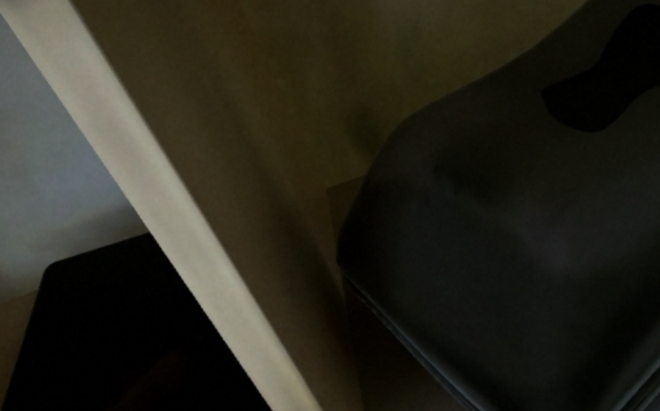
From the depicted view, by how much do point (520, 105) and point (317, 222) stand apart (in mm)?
157

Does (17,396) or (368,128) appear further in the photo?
(368,128)

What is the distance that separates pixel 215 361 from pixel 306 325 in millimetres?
112

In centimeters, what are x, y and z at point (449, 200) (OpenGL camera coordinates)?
(4.2, 0.2, -28.8)

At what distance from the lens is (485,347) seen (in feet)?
0.904

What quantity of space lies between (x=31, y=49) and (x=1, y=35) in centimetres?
31.6

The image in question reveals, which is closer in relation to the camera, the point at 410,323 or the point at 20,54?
the point at 410,323

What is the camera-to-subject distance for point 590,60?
32.8 cm

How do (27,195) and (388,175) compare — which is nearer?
(388,175)

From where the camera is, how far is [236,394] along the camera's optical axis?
1.317 ft

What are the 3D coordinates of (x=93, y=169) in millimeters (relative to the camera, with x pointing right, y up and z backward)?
(-161, 24, -556)

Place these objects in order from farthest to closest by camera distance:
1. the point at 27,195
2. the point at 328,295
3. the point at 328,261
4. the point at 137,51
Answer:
the point at 27,195
the point at 328,261
the point at 328,295
the point at 137,51

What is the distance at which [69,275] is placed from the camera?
1.715 feet

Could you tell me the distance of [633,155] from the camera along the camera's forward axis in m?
0.279

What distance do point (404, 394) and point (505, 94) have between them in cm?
14.9

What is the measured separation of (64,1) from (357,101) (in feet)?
1.004

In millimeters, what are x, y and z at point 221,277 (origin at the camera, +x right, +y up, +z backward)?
(-34, -23, -259)

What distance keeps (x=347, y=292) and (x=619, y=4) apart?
0.200 meters

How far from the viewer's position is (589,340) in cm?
25.6

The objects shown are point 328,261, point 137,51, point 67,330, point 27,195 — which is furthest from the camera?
point 27,195

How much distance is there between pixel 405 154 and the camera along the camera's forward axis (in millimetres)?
316

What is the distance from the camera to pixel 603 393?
256mm

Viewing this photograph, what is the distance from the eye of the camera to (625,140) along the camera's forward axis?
0.287 metres
